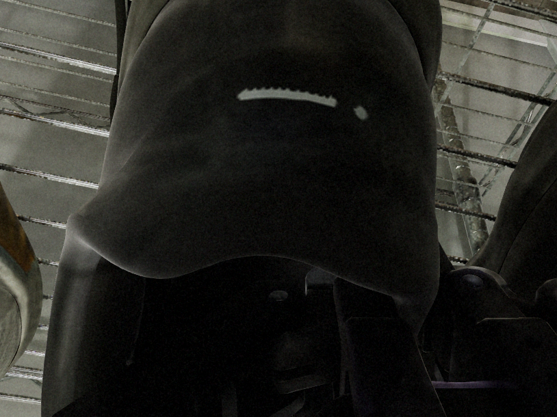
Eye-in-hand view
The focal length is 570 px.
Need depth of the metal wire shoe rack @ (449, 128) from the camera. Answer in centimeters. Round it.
71 cm.
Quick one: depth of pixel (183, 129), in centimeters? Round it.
10 cm.
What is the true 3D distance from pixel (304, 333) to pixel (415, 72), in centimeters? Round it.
6 cm.
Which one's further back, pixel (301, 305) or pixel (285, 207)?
Pixel (301, 305).
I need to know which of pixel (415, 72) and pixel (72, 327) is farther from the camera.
Pixel (72, 327).
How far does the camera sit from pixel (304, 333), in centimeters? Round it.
12 cm.
